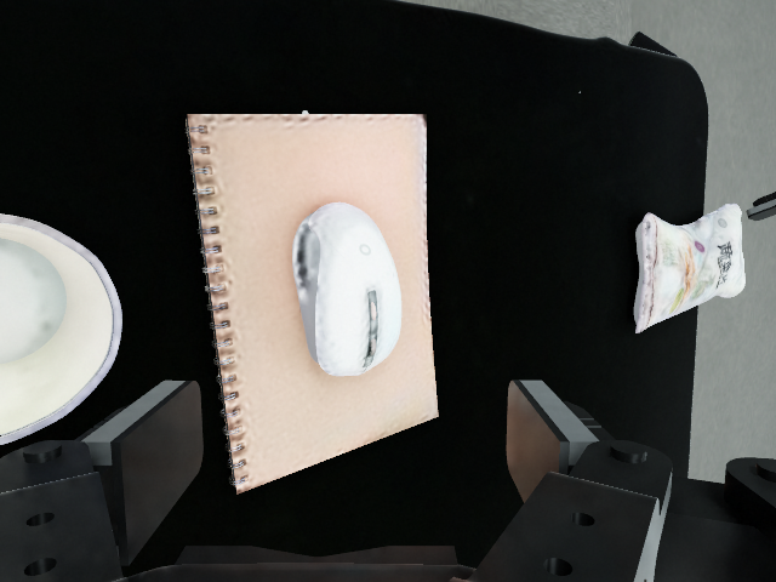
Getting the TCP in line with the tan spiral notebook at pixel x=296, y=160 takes 0.043 meters left and 0.078 meters up.
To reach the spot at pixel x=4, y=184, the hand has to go left.
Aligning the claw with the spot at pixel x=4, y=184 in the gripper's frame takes 0.160 meters left and 0.061 meters up.
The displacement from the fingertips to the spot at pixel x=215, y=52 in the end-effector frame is 0.082 meters left, 0.131 meters up and 0.174 meters forward.
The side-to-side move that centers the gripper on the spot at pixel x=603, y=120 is 0.195 meters right.
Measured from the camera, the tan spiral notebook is 0.306 meters away.
